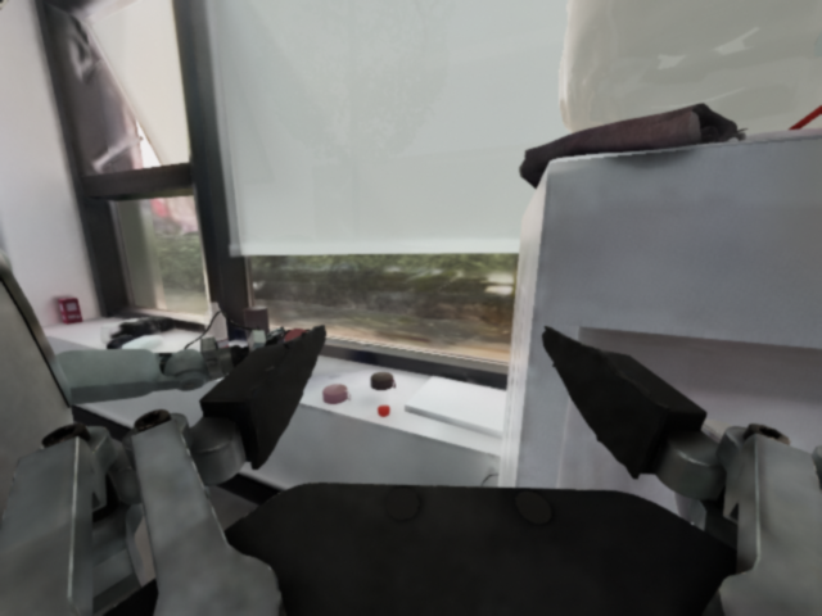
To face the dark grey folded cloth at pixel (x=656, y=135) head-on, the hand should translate 11.2 centimetres to the right and 8.4 centimetres up.
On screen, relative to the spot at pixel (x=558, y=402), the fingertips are higher.
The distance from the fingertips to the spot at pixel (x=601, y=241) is 11.7 centimetres.
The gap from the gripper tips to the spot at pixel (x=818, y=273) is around 19.0 centimetres.
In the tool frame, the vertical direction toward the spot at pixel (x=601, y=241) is up.
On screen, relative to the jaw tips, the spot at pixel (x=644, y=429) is lower.
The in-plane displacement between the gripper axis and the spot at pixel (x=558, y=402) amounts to 8.9 centimetres to the right and 7.4 centimetres down.
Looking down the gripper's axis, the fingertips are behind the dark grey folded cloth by 4.3 centimetres.
